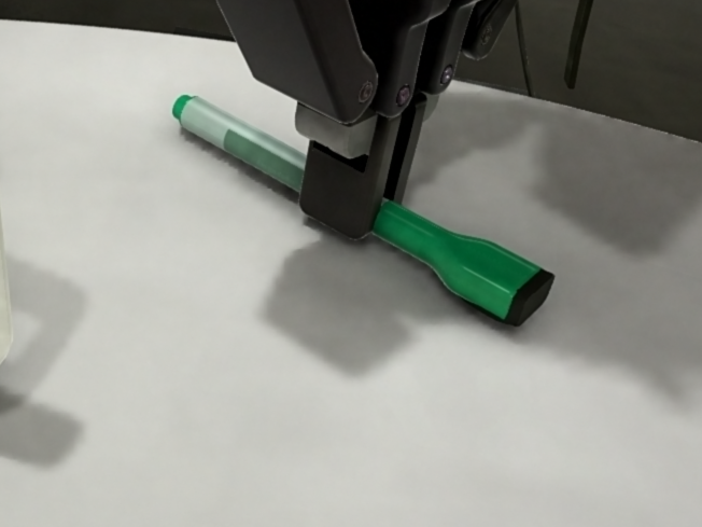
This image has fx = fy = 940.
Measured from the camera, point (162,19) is 2120 millimeters away.
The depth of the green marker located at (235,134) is 265 millimeters.
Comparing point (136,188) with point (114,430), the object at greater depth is point (136,188).
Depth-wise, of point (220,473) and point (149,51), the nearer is point (220,473).
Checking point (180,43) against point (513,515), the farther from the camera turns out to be point (180,43).
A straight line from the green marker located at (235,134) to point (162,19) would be 1969 millimeters long.
